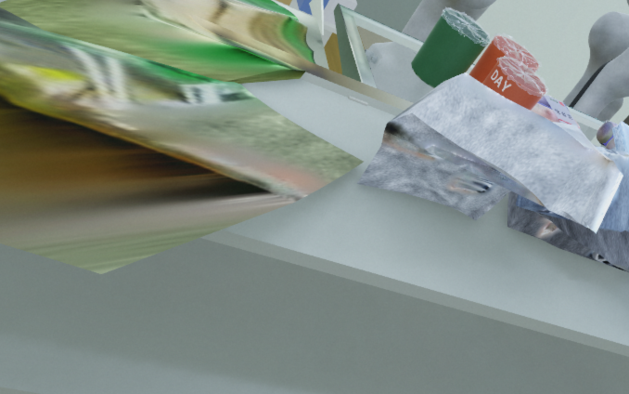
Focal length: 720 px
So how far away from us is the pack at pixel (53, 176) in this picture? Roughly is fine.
19 inches

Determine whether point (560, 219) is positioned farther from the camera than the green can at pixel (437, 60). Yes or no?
no

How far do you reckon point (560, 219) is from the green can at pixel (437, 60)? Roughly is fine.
12 inches

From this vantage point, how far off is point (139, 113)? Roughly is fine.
24 inches

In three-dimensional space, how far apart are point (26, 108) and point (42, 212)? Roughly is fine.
4 inches

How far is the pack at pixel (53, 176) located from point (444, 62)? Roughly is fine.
26 inches

